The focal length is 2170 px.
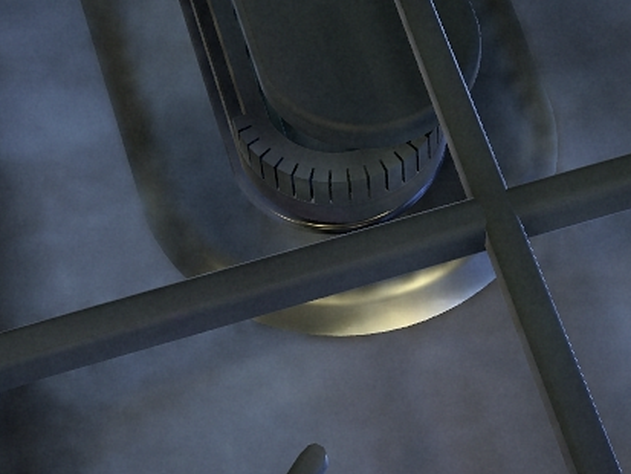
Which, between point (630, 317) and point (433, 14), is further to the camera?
point (630, 317)

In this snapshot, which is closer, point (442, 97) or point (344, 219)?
point (442, 97)

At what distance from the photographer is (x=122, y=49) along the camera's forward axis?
49.0 centimetres

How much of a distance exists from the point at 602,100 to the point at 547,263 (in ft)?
0.142

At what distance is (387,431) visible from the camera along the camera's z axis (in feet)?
1.461

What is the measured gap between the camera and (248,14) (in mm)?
460

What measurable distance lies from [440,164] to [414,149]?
1.9cm

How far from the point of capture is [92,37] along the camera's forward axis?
49.8cm

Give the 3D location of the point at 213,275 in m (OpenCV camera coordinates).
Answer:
(-0.018, 0.007, 0.381)

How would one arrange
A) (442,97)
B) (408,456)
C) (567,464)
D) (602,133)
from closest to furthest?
(567,464), (442,97), (408,456), (602,133)

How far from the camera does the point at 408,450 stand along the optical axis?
443 millimetres

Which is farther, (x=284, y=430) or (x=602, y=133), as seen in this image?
(x=602, y=133)

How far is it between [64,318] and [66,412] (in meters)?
0.077

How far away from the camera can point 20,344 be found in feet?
1.235

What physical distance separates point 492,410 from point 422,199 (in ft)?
0.163

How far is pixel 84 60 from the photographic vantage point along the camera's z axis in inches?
19.48

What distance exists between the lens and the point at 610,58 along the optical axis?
0.486 metres

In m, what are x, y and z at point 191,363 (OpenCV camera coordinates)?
(-0.026, 0.026, 0.456)

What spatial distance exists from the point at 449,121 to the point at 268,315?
8.3cm

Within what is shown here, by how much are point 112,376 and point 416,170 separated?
0.077 meters

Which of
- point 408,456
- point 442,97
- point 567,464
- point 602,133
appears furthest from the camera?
point 602,133

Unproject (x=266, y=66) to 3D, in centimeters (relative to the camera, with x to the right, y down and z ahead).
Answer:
(-1.0, -3.6, 45.3)

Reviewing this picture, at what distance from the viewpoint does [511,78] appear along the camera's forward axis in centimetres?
47.9
